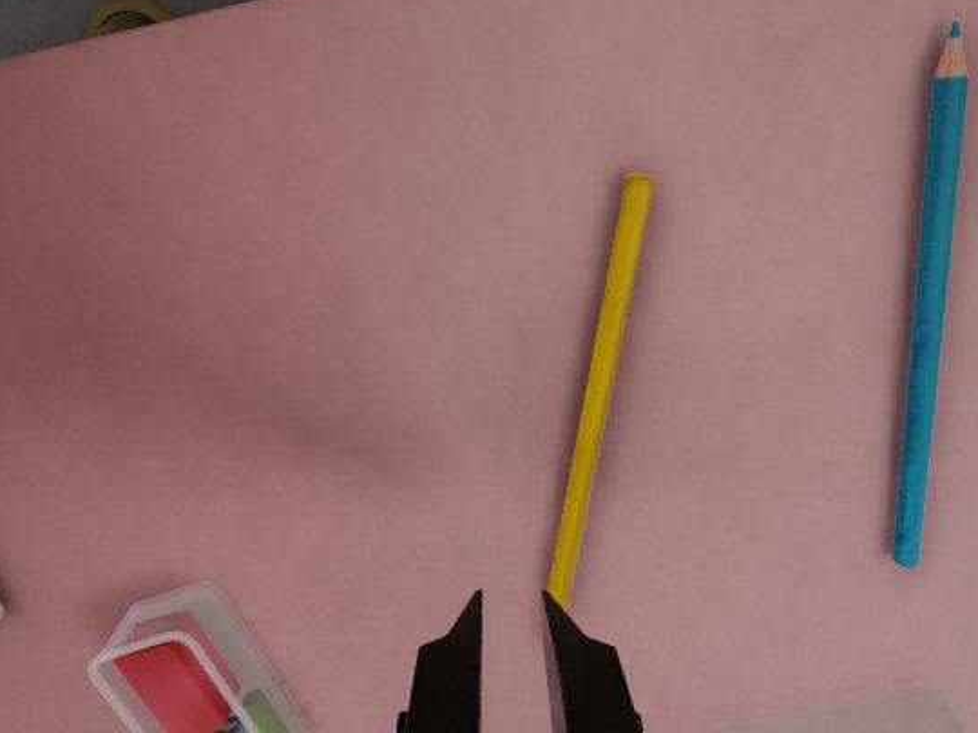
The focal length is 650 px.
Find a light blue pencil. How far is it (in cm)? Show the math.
Position in the image: (933, 266)
Edge pixels: (902, 566), (956, 22)
Apparent size = sqrt((956 - 902)**2 + (566 - 22)**2) = 547 px
True size ~ 16.3 cm
Distance from the camera = focal length * true size / apparent size = 650 * 16.3 / 547 = 19.4 cm
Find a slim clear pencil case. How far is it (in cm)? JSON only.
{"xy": [238, 665], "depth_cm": 21.9}
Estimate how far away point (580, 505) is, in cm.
20.4
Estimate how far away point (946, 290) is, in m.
0.181
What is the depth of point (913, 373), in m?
0.191
